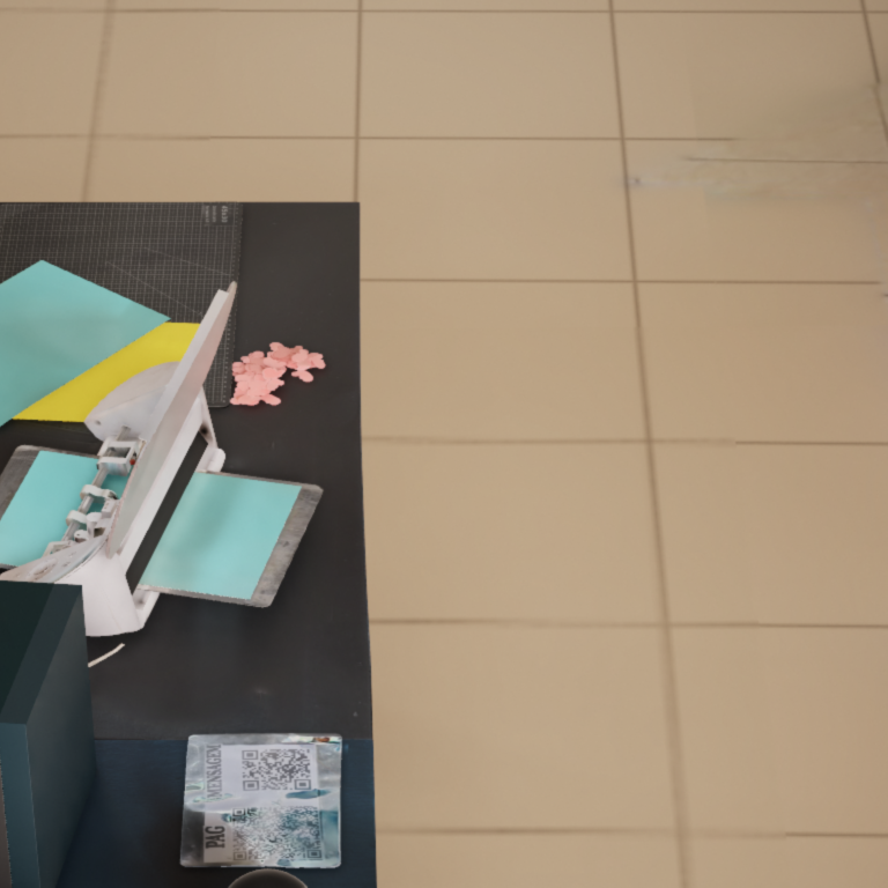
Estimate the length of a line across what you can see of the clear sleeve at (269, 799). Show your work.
Actual size: about 15.3 cm
Opposite edges: (184, 799), (339, 800)
Apparent size = sqrt((339 - 184)^2 + (800 - 799)^2) = 155 px
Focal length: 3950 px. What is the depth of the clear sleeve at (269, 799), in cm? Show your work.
Distance from the camera = focal length * actual size / apparent size = 3950 * 15.3 / 155 = 389.9 cm
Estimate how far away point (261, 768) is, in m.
3.91
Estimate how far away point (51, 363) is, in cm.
453.3
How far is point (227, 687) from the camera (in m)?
4.04
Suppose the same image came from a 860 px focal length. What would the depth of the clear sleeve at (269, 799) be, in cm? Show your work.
Distance from the camera = focal length * actual size / apparent size = 860 * 15.3 / 155 = 84.9 cm
